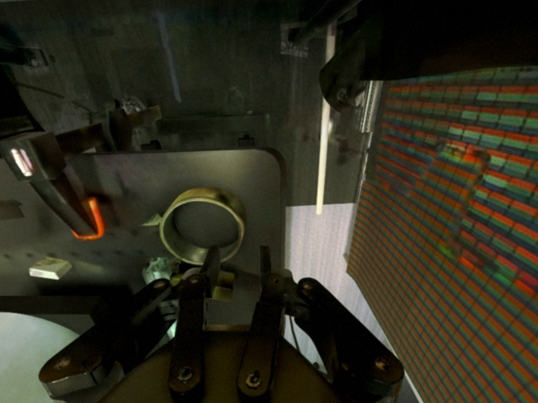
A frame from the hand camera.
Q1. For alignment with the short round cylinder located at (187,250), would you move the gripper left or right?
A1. Left.

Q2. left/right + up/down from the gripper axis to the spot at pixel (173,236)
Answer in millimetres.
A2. 75 millimetres to the left / 13 millimetres down.

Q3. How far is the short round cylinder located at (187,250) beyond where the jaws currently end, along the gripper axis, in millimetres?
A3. 57 millimetres.

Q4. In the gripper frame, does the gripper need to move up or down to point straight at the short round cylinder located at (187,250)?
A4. Down.

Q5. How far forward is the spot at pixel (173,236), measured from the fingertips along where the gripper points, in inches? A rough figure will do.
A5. 2 inches.

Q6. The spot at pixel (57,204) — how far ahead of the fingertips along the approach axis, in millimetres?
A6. 15 millimetres.

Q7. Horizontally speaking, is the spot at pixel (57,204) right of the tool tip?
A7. No.

